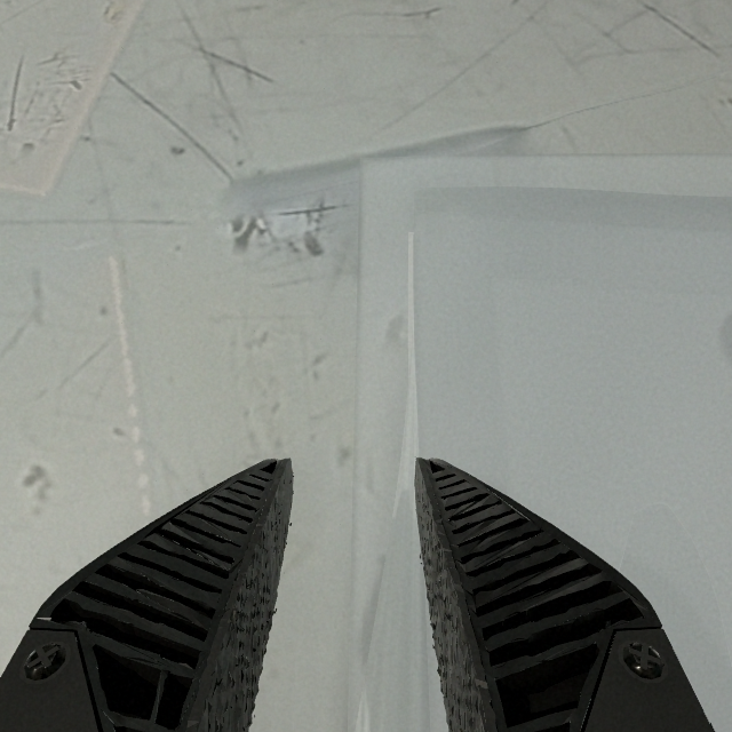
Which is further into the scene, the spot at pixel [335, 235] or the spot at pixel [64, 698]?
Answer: the spot at pixel [335, 235]
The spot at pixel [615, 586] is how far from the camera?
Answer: 8.0 cm
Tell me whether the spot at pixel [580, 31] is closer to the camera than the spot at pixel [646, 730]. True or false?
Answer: false
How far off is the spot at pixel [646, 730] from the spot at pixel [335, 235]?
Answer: 18.0 cm
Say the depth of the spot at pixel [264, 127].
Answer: 23.1 cm
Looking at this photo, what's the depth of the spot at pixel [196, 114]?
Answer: 23.4 cm
